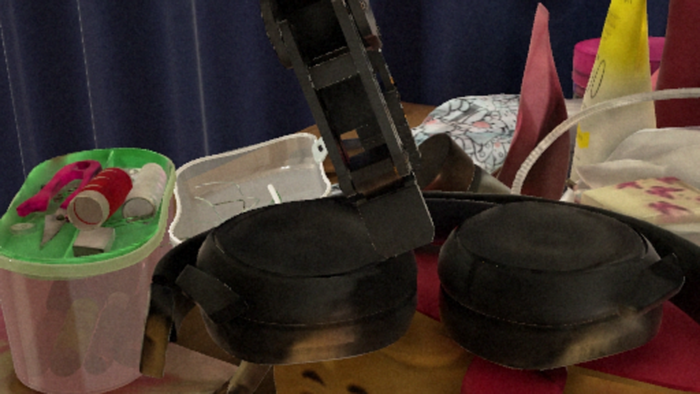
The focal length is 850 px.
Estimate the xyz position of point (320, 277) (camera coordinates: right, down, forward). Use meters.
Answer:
(-0.009, 0.024, 0.257)

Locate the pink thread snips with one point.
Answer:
(74, 168)

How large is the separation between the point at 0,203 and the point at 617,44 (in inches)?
50.06

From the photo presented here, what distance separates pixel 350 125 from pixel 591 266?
85mm

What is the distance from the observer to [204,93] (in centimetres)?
111.1

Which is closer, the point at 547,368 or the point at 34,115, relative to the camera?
the point at 547,368

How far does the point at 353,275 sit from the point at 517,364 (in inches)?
2.25

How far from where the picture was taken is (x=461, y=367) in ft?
0.93

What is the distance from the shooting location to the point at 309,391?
0.32 metres

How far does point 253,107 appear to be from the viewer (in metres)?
1.09

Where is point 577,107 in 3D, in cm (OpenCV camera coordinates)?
(14.0, -5.5, 52.6)

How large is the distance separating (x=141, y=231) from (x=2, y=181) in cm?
114.5

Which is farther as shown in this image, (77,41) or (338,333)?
(77,41)

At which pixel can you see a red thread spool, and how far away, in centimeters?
(96, 207), 39.9 centimeters

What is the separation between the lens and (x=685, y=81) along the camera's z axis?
1.349 feet

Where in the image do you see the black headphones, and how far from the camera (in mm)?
[614,292], 252 mm

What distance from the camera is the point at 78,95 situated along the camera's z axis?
1295 mm

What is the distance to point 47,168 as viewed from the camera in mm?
453

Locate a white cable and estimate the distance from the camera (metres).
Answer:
(613,101), 0.383 metres

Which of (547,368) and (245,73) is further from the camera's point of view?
(245,73)

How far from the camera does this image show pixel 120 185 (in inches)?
15.68
